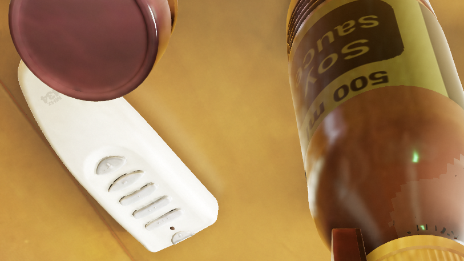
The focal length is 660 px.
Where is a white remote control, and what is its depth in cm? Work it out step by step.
Location: (103, 161)
Opposite edges: (76, 178), (143, 118)
Apparent size = sqrt((143 - 76)^2 + (178 - 118)^2) = 90 px
Actual size ≈ 4.8 cm
Depth = focal length * actual size / apparent size = 660 * 4.8 / 90 = 35.2 cm
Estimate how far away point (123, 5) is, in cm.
20.8
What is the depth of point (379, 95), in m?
0.194
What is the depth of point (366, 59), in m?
0.212
